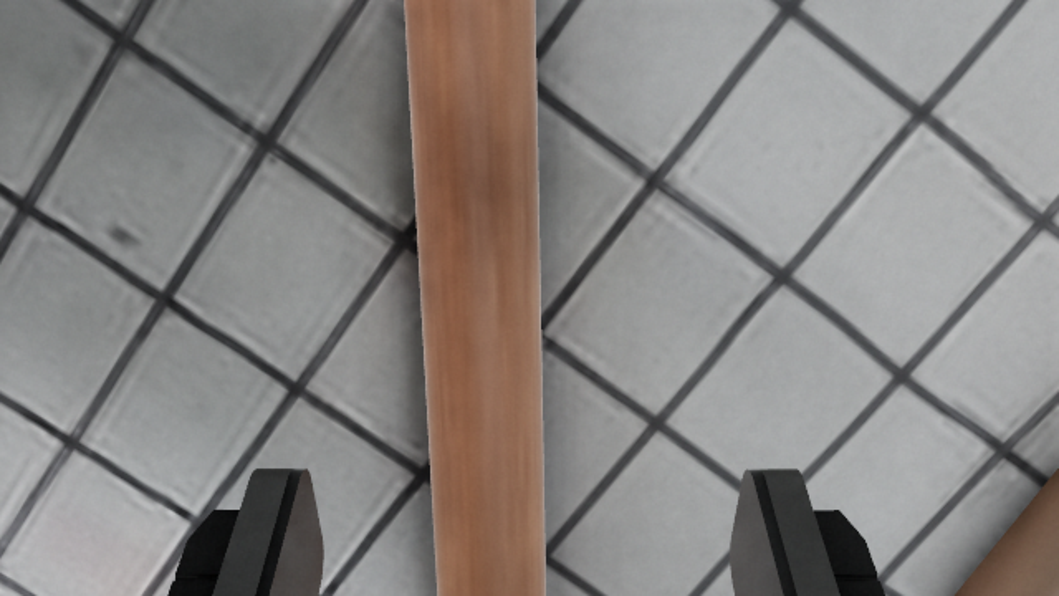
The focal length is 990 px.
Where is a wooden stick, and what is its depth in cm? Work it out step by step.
Position in the image: (483, 434)
Opposite edges: (420, 298), (540, 296)
Apparent size = √((540 - 420)² + (298 - 296)²) = 120 px
Physical size ≈ 2.6 cm
Distance = focal length × physical size / apparent size = 990 × 2.6 / 120 = 21.4 cm
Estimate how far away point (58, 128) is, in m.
0.227
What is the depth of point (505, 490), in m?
0.222
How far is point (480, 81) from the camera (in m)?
0.195
